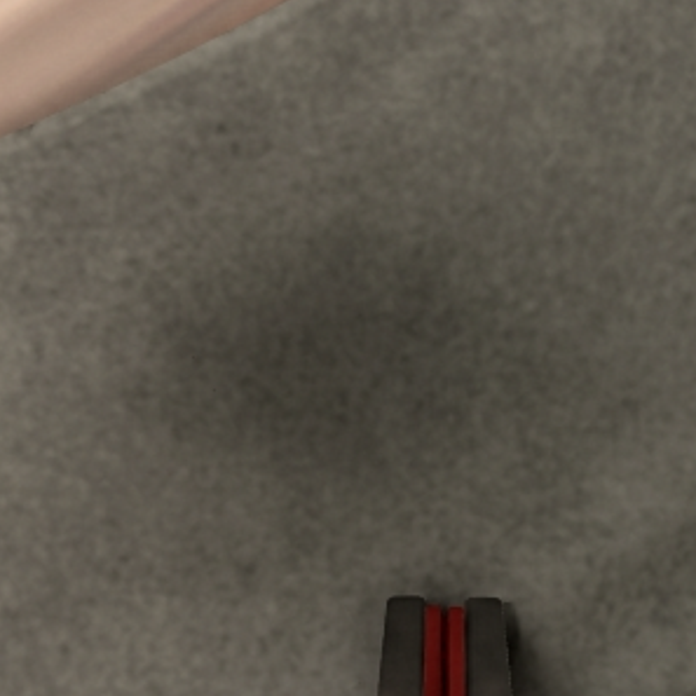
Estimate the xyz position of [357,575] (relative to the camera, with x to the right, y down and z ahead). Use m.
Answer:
(0.002, 0.033, 0.127)

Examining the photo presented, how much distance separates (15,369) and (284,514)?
0.044 m

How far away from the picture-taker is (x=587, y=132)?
0.118 m

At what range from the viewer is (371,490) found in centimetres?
12.6

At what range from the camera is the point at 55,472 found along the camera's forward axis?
0.131 meters

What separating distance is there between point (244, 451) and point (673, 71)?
8.0cm

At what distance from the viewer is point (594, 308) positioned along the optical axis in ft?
0.393

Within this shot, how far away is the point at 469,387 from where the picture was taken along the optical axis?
0.404 feet

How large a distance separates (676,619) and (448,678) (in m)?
0.034

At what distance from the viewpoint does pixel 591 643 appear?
4.79 inches

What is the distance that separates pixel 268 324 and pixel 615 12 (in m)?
0.065

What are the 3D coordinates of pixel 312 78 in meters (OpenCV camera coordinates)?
(-0.005, -0.038, 0.125)

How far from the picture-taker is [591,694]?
122mm

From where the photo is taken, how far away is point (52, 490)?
13.1 centimetres

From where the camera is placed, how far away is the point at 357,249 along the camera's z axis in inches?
4.83

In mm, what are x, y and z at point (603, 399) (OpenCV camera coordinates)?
(36, 7, 121)

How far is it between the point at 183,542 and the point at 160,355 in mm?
27
